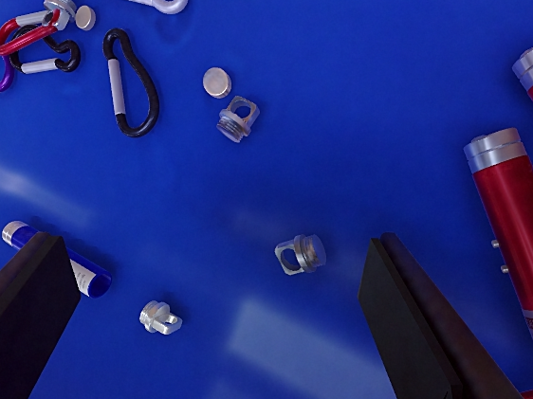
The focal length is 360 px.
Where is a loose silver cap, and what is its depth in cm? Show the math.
Pixel: (306, 246)
Endpoints: (280, 264), (323, 245)
Size in pixels = sqrt((323 - 280)^2 + (264 - 245)^2) = 47 px
Real size: about 1.5 cm
Depth = focal length * real size / size in pixels = 360 * 1.5 / 47 = 11.5 cm
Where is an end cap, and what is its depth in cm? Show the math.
Pixel: (230, 120)
Endpoints: (227, 137), (246, 99)
Size in pixels = sqrt((246 - 227)^2 + (137 - 99)^2) = 42 px
Real size: about 1.5 cm
Depth = focal length * real size / size in pixels = 360 * 1.5 / 42 = 12.9 cm
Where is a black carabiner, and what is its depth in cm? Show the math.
Pixel: (119, 106)
Endpoints: (122, 28), (142, 136)
Size in pixels = sqrt((142 - 122)^2 + (136 - 28)^2) = 110 px
Real size: about 4.5 cm
Depth = focal length * real size / size in pixels = 360 * 4.5 / 110 = 14.7 cm
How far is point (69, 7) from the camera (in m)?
0.157
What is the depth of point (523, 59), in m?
0.090
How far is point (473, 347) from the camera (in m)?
0.062
